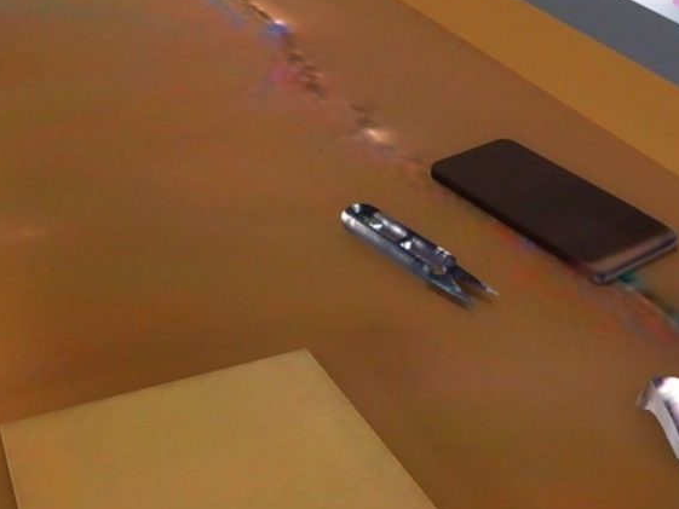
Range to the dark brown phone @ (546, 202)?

792 mm

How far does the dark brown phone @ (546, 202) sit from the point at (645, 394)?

193 mm

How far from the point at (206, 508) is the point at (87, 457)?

59 mm

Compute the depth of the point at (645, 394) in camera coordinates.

626 mm

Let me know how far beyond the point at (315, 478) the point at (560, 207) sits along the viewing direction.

223 mm

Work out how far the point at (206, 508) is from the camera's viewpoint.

544 mm

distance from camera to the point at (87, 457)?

568 mm

